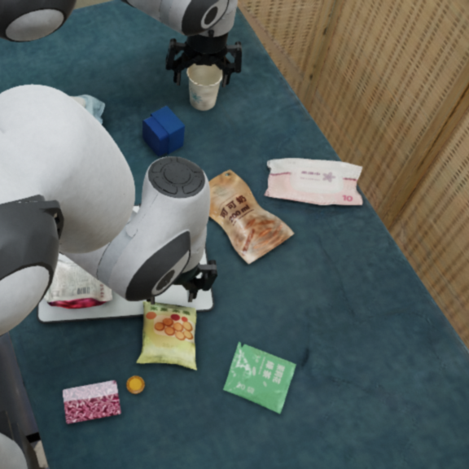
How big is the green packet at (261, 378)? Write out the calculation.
Actual size ≈ 9.9 cm
Opposite edges: (230, 366), (288, 388)
Size in pixels = sqrt((288 - 230)^2 + (388 - 366)^2) = 62 px
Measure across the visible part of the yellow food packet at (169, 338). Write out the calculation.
Actual size ≈ 10.2 cm
Opposite edges: (167, 362), (172, 304)
Size in pixels = sqrt((172 - 167)^2 + (362 - 304)^2) = 58 px
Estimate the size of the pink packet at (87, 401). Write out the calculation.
Actual size ≈ 8.7 cm
Opposite edges: (64, 406), (118, 396)
Size in pixels = sqrt((118 - 64)^2 + (406 - 396)^2) = 55 px
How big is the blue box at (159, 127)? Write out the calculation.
Actual size ≈ 8.5 cm
Opposite edges: (150, 116), (177, 148)
Size in pixels = sqrt((177 - 150)^2 + (148 - 116)^2) = 42 px
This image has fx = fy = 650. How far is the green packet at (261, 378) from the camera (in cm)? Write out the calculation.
Depth = focal length * actual size / size in pixels = 650 * 9.9 / 62 = 103.8 cm
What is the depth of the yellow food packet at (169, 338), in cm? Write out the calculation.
Depth = focal length * actual size / size in pixels = 650 * 10.2 / 58 = 114.3 cm
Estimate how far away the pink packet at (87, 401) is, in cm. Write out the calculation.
Depth = focal length * actual size / size in pixels = 650 * 8.7 / 55 = 102.8 cm
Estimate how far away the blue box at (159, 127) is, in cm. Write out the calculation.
Depth = focal length * actual size / size in pixels = 650 * 8.5 / 42 = 131.5 cm
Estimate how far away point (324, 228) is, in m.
1.219
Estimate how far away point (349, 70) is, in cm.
174.1
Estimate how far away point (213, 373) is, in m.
1.066
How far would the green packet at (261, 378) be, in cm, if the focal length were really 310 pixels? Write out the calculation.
Depth = focal length * actual size / size in pixels = 310 * 9.9 / 62 = 49.5 cm
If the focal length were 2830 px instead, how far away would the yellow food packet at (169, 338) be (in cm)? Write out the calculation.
Depth = focal length * actual size / size in pixels = 2830 * 10.2 / 58 = 497.7 cm
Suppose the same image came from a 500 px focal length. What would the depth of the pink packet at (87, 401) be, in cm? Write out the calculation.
Depth = focal length * actual size / size in pixels = 500 * 8.7 / 55 = 79.1 cm
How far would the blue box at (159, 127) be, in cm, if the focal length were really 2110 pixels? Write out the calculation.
Depth = focal length * actual size / size in pixels = 2110 * 8.5 / 42 = 427.0 cm
